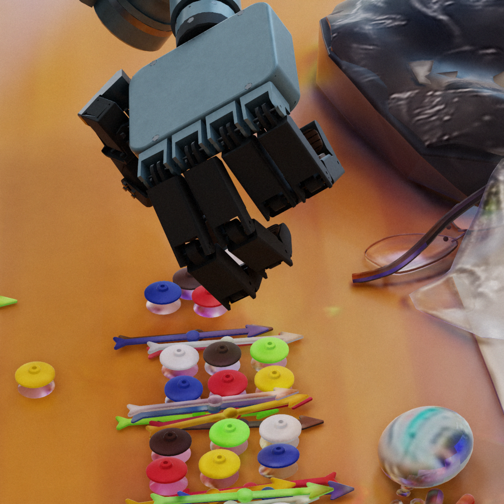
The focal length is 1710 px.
Q1. Ignore everything else; how wide is the red plastic disc seen at (168, 481) (cm)?
A1. 2.1

Q2. Find the distance between the blue white ball seen at (439, 437) and the camera. Answer in cm.
A2. 96.6

Q3. What's the actual width across the blue white ball seen at (439, 437) (cm)?
A3. 5.6

